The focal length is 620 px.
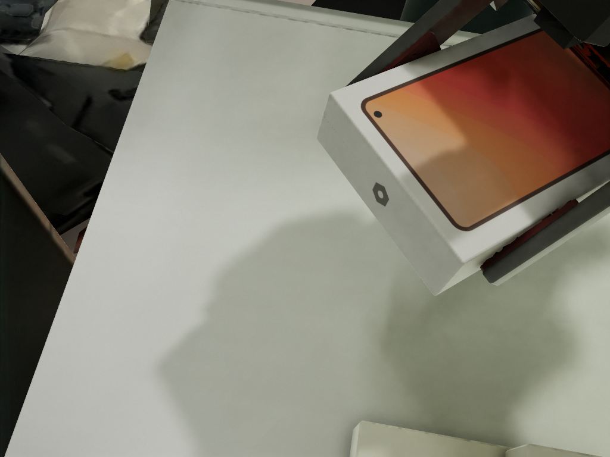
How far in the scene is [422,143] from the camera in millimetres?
226

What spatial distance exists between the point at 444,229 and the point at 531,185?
4.2 centimetres

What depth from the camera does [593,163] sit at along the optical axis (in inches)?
9.29

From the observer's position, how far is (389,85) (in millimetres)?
238

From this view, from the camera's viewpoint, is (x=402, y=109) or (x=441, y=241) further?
(x=402, y=109)

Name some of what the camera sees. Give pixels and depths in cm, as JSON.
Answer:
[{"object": "white phone box", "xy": [439, 285], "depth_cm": 22.1}]

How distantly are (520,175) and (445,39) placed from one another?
0.069 m

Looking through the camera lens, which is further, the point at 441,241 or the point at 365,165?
the point at 365,165

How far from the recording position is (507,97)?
24.6 centimetres

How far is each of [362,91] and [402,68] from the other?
0.022 metres

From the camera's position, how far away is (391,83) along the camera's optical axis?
23.9cm

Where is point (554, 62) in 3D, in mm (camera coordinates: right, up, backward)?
(106, 70, -261)

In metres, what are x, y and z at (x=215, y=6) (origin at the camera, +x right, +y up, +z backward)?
(-0.057, 0.141, -0.391)

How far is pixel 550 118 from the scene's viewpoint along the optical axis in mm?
244

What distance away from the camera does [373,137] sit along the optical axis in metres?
0.224

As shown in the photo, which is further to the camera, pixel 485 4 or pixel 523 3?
pixel 523 3

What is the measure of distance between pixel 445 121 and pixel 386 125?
0.079 feet

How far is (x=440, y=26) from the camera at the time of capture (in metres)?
0.244
